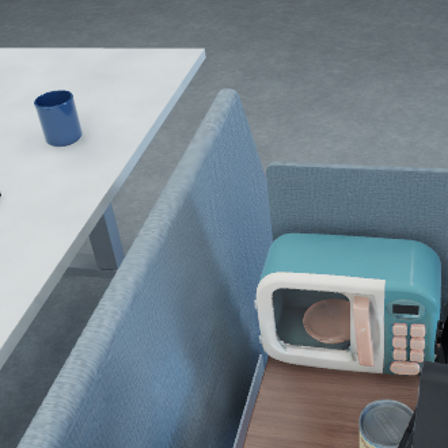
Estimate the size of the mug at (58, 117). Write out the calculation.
Physical span ≈ 12.4 cm
Endpoints: (51, 91), (67, 146)
Apparent span = sqrt((67 - 51)^2 + (146 - 91)^2) = 57 px
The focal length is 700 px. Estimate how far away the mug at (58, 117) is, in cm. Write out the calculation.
Distance from the camera = focal length * physical span / apparent span = 700 * 12.4 / 57 = 152.3 cm
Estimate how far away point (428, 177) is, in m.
0.87
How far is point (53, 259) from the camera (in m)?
1.15
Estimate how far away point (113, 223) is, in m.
2.14
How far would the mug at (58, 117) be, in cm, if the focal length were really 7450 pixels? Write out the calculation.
Distance from the camera = focal length * physical span / apparent span = 7450 * 12.4 / 57 = 1620.7 cm
